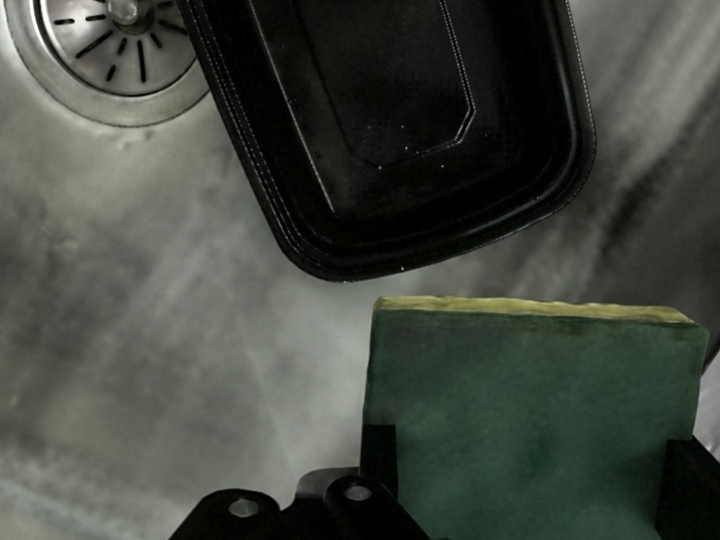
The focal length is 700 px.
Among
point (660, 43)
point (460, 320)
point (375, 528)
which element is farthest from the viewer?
point (660, 43)

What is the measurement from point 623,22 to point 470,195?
0.110 meters

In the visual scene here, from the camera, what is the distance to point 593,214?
1.173 feet

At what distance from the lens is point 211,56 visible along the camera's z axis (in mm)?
304

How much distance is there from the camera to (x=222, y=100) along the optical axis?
1.006 feet

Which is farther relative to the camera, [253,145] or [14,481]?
[14,481]

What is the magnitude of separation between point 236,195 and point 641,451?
264 mm

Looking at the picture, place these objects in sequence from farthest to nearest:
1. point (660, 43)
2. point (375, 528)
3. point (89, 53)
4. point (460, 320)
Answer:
point (89, 53)
point (660, 43)
point (460, 320)
point (375, 528)

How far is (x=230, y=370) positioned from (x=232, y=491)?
0.278 metres

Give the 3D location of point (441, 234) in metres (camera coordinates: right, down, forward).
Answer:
(0.038, -0.016, 0.324)

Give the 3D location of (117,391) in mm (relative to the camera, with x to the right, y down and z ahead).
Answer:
(-138, 69, 392)

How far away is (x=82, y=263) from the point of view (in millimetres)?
376

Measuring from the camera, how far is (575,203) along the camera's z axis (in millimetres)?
360

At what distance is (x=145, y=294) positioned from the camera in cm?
37.9

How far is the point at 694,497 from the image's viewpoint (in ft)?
0.436

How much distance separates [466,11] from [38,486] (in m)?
0.347

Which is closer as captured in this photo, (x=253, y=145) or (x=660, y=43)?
(x=253, y=145)

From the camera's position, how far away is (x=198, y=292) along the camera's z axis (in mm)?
379

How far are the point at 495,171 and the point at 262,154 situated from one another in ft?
0.392

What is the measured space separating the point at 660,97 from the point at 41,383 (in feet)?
1.189

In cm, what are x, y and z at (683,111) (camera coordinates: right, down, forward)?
(15.5, -7.6, 33.7)

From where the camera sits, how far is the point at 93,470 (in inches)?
15.84

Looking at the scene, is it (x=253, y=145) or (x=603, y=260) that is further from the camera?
(x=603, y=260)
